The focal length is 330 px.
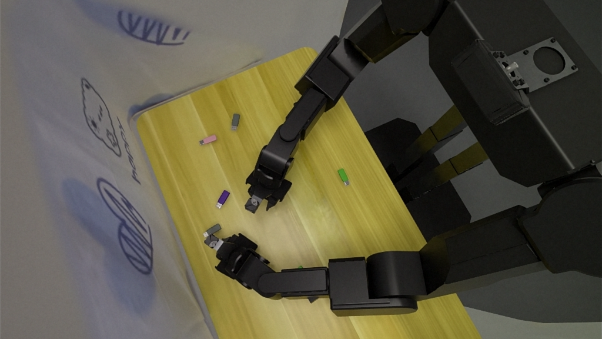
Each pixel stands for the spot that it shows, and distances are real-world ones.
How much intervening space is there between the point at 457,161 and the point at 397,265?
0.32 metres

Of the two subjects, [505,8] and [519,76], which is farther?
[505,8]

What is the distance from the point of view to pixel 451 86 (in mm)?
508

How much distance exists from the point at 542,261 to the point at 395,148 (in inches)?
44.01

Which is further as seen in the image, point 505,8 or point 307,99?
point 307,99

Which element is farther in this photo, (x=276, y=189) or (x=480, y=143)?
(x=276, y=189)

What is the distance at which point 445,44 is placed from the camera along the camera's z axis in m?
0.48

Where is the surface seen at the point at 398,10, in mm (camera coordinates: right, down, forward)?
(157, -255, 533)

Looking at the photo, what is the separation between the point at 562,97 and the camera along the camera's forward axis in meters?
0.40

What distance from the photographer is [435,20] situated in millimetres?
493

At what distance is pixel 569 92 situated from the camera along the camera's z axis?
1.322ft

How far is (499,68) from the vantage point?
1.157ft

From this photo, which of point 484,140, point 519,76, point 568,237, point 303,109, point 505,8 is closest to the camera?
point 519,76

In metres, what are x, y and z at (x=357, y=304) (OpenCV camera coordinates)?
(0.109, 0.258, 0.635)

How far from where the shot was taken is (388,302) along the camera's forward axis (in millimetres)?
623

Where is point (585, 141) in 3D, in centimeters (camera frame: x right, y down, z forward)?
(33.2, -3.2, 38.6)

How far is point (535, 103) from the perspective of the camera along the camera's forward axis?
397 millimetres

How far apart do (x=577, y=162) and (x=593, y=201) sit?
5.0 cm

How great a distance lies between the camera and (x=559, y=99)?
400 mm

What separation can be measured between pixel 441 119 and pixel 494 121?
0.44 meters

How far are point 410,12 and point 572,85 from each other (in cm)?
24.0

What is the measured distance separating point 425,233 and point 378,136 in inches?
18.83

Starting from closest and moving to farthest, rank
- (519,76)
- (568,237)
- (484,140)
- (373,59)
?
(519,76) < (568,237) < (484,140) < (373,59)
